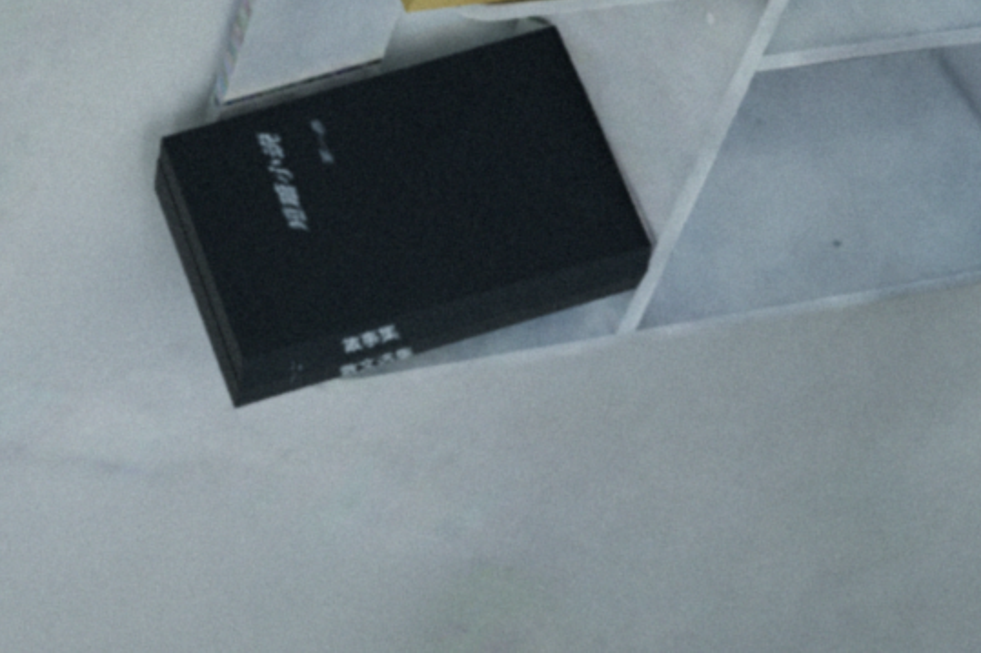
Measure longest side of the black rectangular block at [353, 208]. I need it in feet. 0.8
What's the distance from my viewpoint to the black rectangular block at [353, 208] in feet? 6.3
